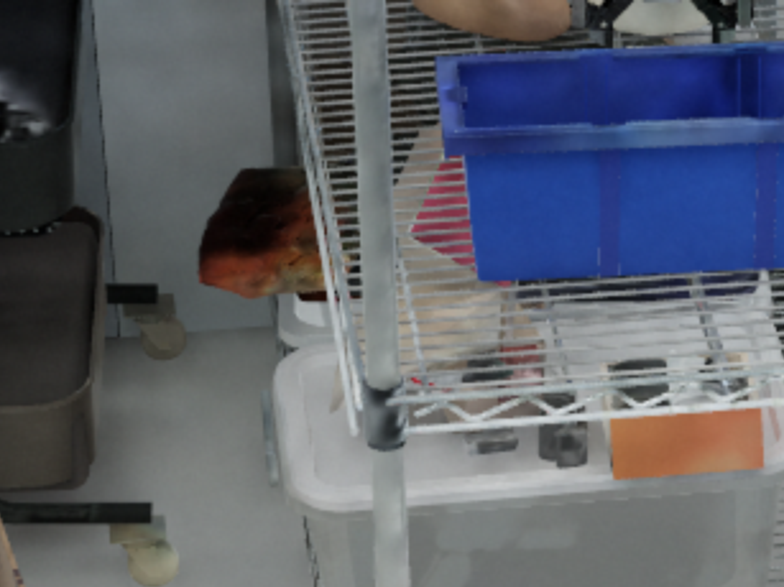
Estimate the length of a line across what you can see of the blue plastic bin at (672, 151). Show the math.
True size: about 17.6 cm
Edges: (676, 46), (687, 273)
Size in the image = sqrt((687 - 676)^2 + (273 - 46)^2) = 227 px
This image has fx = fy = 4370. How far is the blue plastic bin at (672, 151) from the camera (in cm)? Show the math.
Distance = focal length * true size / size in the image = 4370 * 17.6 / 227 = 338.8 cm
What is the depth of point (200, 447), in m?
4.509
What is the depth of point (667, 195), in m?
3.254
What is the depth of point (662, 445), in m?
3.823
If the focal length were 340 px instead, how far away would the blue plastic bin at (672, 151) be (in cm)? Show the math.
Distance = focal length * true size / size in the image = 340 * 17.6 / 227 = 26.4 cm
